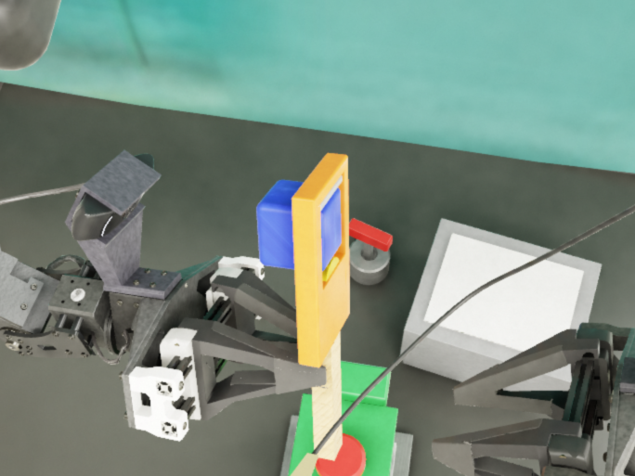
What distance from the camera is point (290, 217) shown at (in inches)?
21.97

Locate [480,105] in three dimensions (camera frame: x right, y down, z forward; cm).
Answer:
(17.7, -14.5, 108.7)

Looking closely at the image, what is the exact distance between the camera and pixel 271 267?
1063mm

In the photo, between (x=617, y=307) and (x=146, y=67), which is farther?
(x=146, y=67)

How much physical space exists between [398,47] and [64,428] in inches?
20.49

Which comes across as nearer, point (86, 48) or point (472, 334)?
point (472, 334)

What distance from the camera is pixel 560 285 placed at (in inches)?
37.71

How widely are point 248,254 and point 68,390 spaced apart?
237 millimetres

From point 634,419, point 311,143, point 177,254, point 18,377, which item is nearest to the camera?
point 634,419

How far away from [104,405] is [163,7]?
1.389 feet

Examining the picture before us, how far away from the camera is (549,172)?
1.119m

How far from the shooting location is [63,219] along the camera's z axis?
109.5 cm

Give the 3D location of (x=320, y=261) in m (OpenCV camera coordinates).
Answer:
(0.002, 0.013, 0.560)

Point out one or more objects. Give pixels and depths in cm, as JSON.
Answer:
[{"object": "red handle", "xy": [381, 242], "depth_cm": 98.9}]

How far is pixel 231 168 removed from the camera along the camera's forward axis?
1.126 metres

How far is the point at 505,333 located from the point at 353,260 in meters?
0.181

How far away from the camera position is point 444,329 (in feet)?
3.081

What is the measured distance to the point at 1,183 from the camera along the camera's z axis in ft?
3.674
